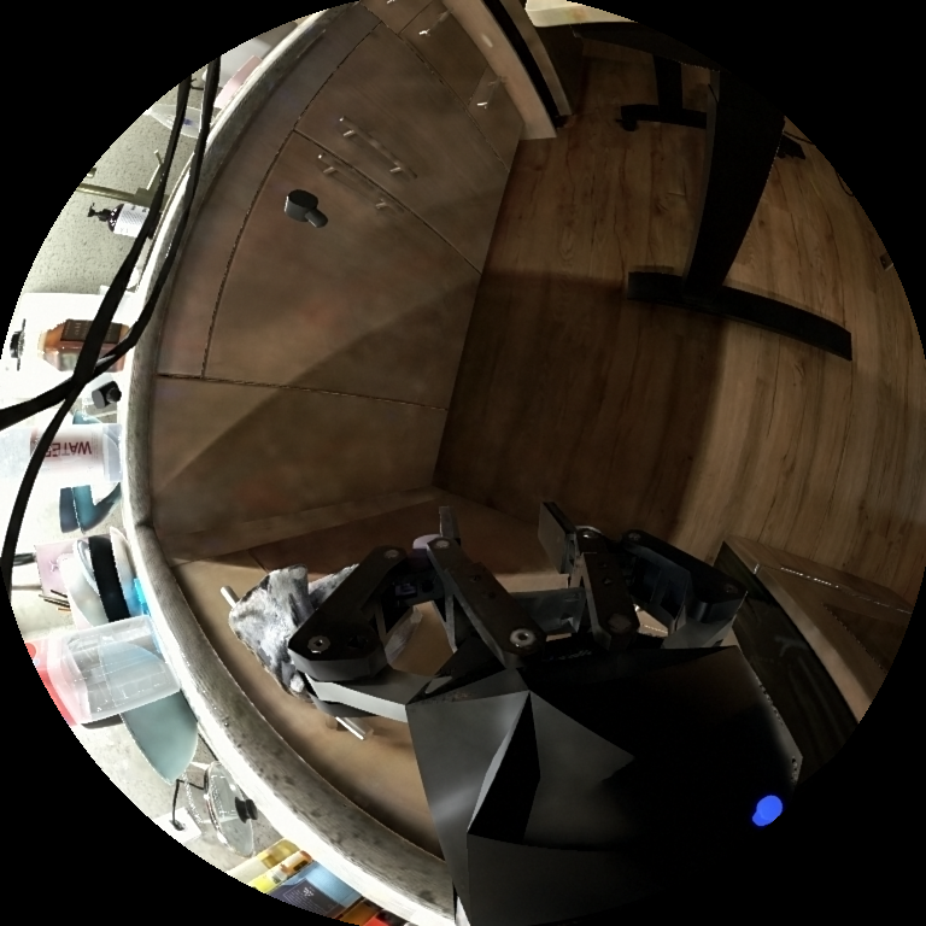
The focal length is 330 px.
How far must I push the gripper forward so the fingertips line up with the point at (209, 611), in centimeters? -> 6.2 centimeters.
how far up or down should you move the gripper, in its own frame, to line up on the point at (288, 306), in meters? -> 0.193 meters up.
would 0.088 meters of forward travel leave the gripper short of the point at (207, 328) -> Yes.
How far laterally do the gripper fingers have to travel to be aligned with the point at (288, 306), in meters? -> 0.253 meters to the left.
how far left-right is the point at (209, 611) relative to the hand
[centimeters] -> 27.7 centimeters to the left.
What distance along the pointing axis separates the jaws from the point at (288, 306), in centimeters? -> 31.5 centimeters.
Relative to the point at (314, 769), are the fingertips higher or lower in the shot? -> Higher.
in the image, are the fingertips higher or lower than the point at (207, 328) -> Lower.
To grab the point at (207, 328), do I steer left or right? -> Left.
